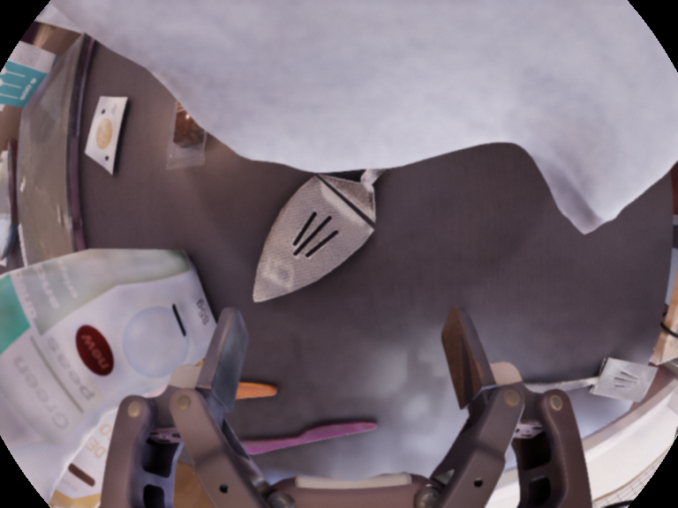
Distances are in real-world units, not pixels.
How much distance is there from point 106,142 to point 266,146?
0.299m

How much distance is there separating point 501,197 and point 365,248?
116 millimetres

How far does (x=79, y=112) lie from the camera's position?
202 millimetres

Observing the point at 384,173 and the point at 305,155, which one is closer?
the point at 305,155

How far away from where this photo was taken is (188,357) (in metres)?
0.159

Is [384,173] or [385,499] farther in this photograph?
[384,173]

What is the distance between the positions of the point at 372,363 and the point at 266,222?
0.480ft

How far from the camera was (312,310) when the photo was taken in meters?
0.209

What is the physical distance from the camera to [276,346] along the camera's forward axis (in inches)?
8.62

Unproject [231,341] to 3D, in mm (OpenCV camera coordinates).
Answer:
(-40, 33, 90)

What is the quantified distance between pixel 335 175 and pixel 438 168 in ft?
0.255

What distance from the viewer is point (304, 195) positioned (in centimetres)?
18.7

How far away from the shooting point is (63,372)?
67 mm

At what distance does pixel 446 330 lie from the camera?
105mm

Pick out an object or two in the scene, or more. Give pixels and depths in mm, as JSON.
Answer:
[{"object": "purple knife", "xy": [257, 449], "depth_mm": 243}, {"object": "orange knife", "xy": [245, 392], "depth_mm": 227}, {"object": "small white packet", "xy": [114, 108], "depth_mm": 196}, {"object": "dark flat slab", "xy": [51, 211], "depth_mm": 208}]

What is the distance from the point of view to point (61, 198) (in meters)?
0.202

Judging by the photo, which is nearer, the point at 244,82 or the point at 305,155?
the point at 244,82

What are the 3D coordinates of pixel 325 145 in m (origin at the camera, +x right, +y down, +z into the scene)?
(-0.004, -0.032, 0.073)
